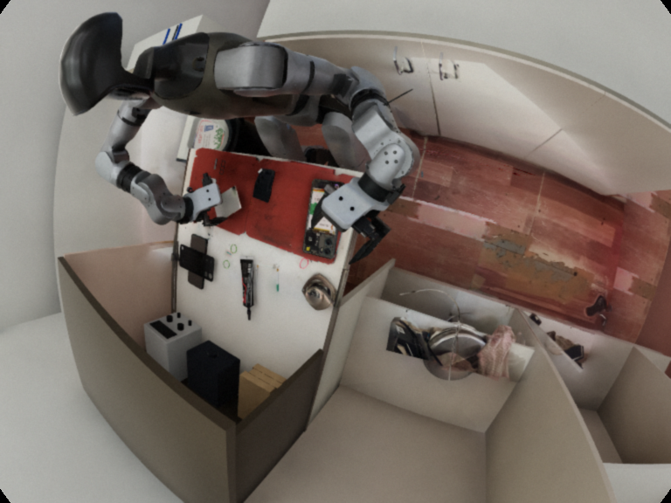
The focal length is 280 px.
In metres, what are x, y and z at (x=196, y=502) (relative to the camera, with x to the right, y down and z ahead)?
(-0.282, 0.508, 0.362)

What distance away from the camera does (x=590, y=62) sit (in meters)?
0.29

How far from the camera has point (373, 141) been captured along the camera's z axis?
353 mm

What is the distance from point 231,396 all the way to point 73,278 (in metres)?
0.57

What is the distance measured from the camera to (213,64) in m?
0.31

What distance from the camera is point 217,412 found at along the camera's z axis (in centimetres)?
27.4

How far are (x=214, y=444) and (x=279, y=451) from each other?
0.39 metres

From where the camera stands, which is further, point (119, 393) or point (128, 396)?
point (119, 393)

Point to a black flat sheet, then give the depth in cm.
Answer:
[263,191], 65.2 cm

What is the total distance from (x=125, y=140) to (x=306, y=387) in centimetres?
68.1

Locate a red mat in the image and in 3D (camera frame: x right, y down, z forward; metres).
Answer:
(285, 230), at (-0.116, -0.049, 0.645)

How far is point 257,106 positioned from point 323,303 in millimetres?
423

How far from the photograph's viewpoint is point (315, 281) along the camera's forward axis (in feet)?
2.04

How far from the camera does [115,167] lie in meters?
0.45

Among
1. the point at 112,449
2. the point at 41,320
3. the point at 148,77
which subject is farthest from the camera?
the point at 41,320

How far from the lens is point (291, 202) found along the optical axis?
2.066 feet

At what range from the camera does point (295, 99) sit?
56.0 cm

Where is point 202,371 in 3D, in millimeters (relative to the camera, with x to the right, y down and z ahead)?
(-386, 348, 707)

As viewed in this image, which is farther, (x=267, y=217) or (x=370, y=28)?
(x=267, y=217)

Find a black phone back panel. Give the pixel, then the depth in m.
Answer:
(190, 260), 0.782 m
